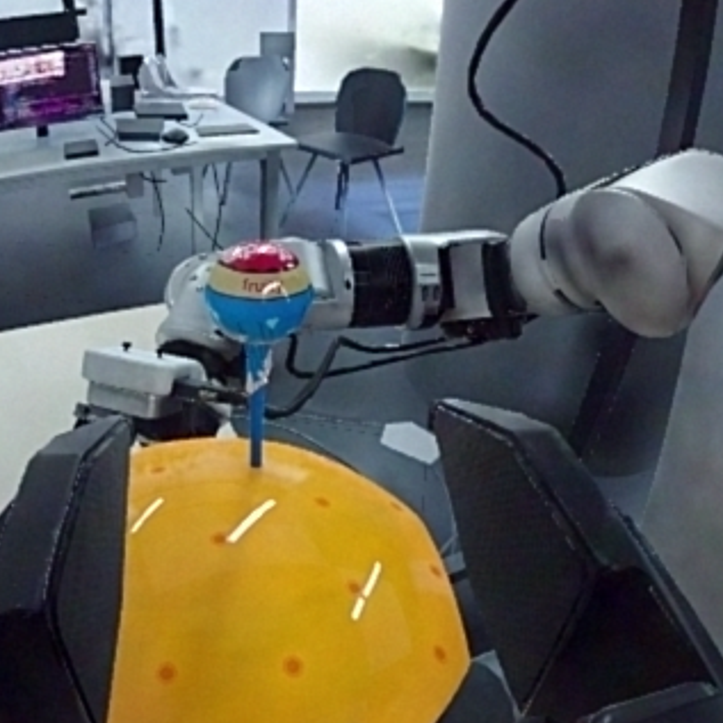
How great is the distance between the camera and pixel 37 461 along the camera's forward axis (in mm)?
67

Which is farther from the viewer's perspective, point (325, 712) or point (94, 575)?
point (325, 712)

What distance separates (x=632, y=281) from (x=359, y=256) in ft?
0.63

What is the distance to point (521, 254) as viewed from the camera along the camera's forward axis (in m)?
0.35

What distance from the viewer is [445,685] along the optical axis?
0.505 feet

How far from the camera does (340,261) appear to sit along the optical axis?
0.39 meters

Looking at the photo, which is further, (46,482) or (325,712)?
(325,712)

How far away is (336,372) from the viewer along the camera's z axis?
0.42m

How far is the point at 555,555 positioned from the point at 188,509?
0.12 metres

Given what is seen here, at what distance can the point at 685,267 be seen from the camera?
22.9 cm

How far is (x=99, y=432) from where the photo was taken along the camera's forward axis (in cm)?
8.3

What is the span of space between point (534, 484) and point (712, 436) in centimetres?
18.2

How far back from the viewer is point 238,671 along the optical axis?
130 mm

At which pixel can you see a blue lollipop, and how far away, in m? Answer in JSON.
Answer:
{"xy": [265, 272], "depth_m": 0.138}

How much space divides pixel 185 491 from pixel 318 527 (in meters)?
0.04

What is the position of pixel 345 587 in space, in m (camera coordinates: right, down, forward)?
(-0.003, 0.058, 0.155)

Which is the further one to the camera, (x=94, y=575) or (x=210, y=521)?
(x=210, y=521)

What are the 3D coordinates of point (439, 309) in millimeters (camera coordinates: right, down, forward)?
(52, -35, 415)
